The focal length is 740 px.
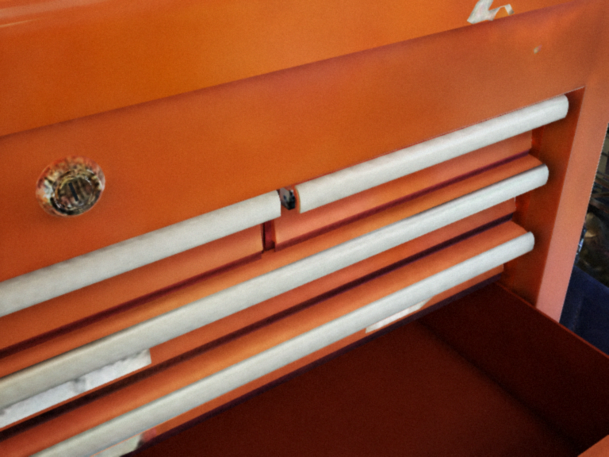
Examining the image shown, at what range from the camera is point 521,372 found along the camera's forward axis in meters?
0.48

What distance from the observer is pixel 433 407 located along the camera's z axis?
19.15 inches

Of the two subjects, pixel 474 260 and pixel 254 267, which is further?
pixel 474 260

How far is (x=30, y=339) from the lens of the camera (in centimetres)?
28.4

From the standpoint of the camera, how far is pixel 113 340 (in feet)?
0.96

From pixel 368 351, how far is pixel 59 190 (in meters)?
0.34

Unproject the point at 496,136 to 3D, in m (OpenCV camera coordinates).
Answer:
(0.095, -0.045, 0.365)

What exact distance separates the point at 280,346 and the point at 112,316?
0.09 m

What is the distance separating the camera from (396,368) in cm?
51.7

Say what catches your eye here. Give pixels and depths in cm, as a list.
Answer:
- drawer (339, 258): 34.5 cm

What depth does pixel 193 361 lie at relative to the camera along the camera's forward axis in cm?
34.6

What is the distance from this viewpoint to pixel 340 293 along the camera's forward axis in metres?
0.39

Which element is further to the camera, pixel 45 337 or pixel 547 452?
pixel 547 452

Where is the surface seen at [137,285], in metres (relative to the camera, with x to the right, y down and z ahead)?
(-0.068, 0.023, 0.301)

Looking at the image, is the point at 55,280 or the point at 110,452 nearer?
the point at 55,280

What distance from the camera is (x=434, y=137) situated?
34.7 centimetres

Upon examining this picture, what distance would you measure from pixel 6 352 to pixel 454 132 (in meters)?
0.22

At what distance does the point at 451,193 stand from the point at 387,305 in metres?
0.07
